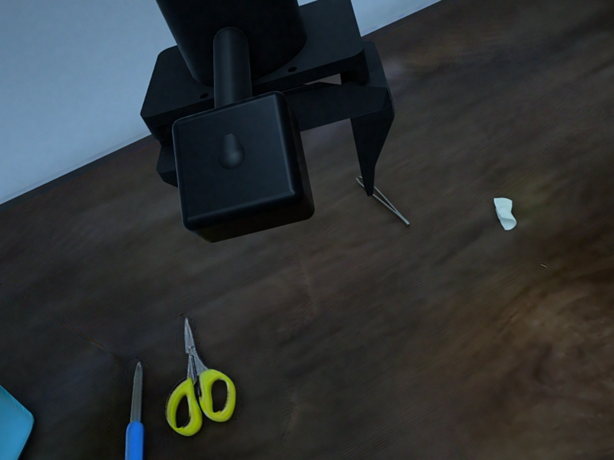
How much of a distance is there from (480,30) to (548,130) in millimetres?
203

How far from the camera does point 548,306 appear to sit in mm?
354

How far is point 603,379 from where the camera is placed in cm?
31.3

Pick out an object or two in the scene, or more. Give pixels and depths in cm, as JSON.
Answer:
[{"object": "tweezers", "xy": [399, 215], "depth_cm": 43.9}, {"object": "yellow handled scissors", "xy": [195, 418], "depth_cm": 36.4}, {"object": "white strip", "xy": [500, 206], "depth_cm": 41.5}, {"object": "blue handled nail file", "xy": [134, 441], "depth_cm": 36.8}]

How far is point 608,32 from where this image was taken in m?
0.539

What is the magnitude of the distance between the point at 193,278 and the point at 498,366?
10.33 inches

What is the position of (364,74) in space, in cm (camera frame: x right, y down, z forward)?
(2.4, -6.6, 22.1)

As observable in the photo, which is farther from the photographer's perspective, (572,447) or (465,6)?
(465,6)

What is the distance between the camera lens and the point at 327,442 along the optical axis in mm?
334

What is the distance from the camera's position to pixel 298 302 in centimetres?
41.5

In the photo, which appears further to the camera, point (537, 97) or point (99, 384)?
point (537, 97)

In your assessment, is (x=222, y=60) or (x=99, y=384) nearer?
(x=222, y=60)

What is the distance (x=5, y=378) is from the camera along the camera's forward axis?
44.8 centimetres

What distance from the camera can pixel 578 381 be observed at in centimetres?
31.6

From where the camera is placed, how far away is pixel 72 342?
17.90 inches

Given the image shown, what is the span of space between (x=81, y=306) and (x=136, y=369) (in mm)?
109

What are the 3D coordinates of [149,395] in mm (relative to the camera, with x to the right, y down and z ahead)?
(-119, 125, 396)

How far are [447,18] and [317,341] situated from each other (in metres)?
0.465
